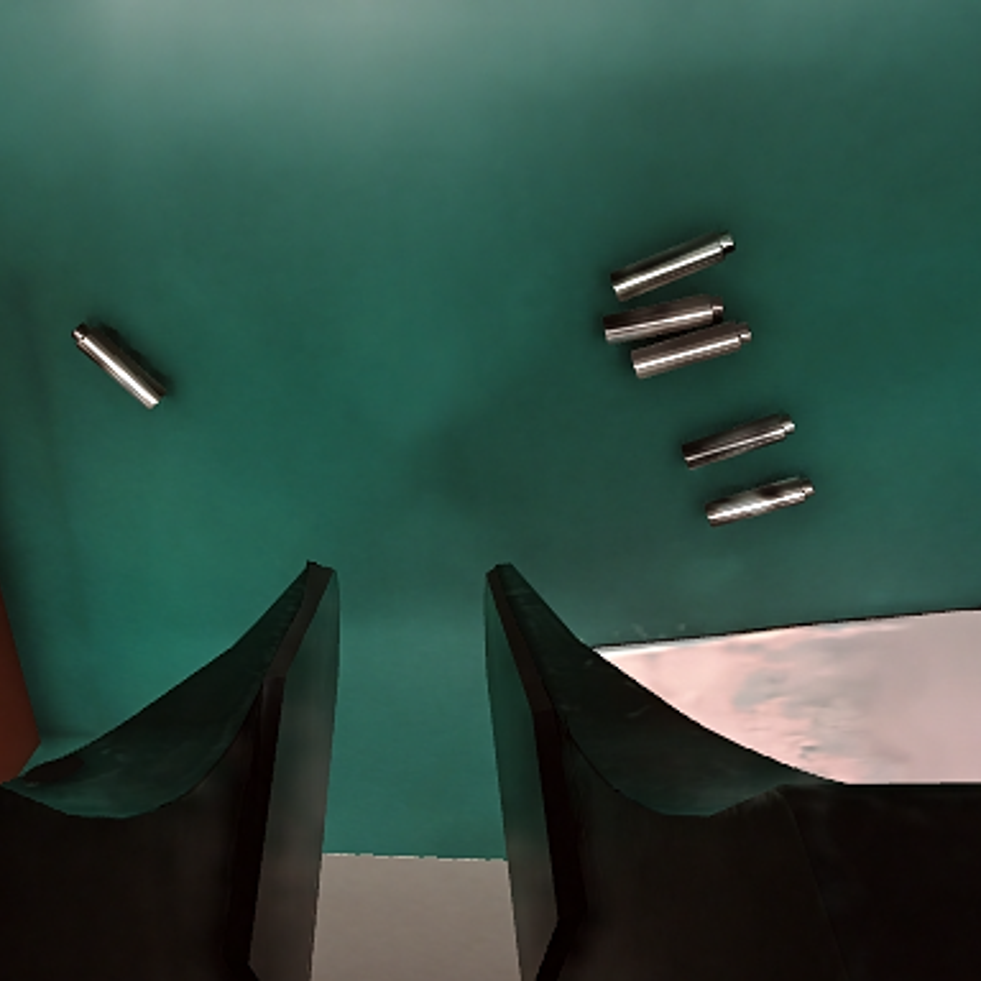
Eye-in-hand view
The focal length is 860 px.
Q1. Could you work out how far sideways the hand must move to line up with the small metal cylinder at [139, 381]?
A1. Left by 54 mm.

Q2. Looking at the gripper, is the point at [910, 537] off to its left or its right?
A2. Right.

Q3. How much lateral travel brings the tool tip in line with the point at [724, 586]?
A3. Right by 72 mm.

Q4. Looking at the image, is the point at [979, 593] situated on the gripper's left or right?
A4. Right.

